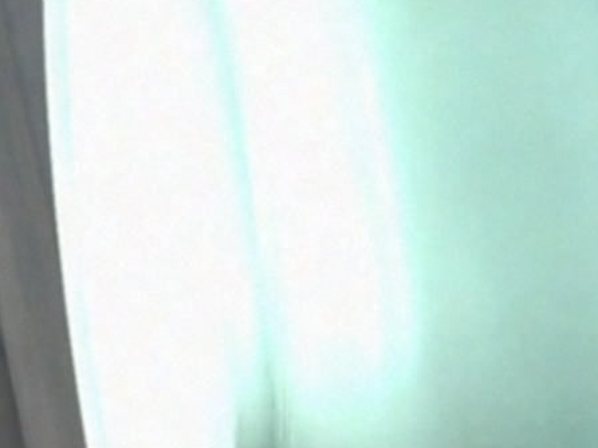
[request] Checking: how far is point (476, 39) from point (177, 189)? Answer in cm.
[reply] roughly 5.9 centimetres
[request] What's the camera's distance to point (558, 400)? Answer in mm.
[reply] About 76 millimetres.
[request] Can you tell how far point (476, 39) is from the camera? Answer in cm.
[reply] Roughly 7.6 centimetres.
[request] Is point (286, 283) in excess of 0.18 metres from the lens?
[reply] no
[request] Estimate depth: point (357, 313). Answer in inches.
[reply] I'd estimate 3.1 inches.
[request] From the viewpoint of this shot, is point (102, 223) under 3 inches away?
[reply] no
